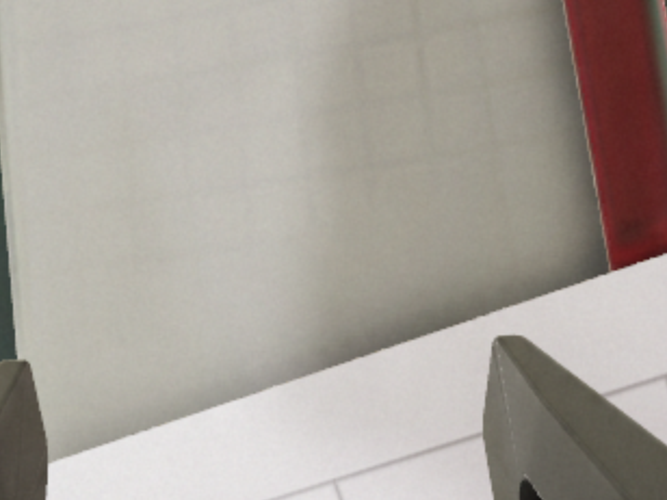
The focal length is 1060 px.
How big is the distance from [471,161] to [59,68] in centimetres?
9.1

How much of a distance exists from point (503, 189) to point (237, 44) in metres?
0.063

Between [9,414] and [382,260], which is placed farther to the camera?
[382,260]

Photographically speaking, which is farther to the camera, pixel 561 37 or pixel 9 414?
pixel 561 37

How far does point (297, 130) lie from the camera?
0.704 feet

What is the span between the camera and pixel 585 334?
0.182m

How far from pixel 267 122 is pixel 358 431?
0.220 feet

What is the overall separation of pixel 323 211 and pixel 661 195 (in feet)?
0.208

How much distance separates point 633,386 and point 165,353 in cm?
9.1

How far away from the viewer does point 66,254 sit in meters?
0.221

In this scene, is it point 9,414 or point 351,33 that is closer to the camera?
point 9,414

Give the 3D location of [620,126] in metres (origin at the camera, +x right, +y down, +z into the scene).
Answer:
(0.052, -0.022, 0.195)

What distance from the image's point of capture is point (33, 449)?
0.347 ft

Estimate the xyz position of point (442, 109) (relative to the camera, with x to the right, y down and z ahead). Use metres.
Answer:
(0.021, -0.028, 0.209)

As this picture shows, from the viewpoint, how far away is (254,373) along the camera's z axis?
0.210 m

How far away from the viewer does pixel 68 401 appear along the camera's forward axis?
21.6cm

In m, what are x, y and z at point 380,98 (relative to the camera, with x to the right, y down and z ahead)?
(0.009, -0.030, 0.212)

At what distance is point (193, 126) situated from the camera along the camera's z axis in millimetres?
219

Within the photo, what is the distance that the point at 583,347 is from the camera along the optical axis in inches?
7.15

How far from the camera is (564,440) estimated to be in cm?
8.7

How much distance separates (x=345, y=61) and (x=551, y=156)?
45 millimetres
